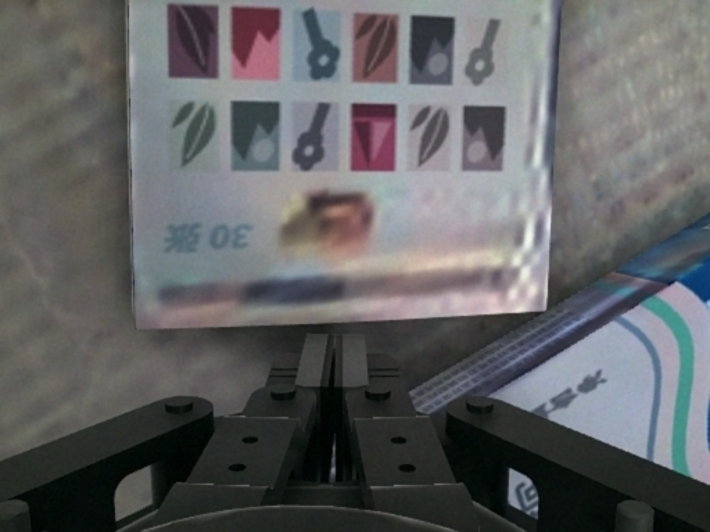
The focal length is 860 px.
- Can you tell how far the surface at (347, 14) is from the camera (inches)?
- Around 7.4 in
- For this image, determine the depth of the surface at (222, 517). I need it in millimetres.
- Around 67 mm
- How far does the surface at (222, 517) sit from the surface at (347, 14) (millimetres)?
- Around 142 mm
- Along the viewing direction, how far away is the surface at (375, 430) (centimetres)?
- Around 13.1 cm
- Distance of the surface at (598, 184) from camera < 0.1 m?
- No
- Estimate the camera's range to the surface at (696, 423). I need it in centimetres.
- Around 20.5 cm
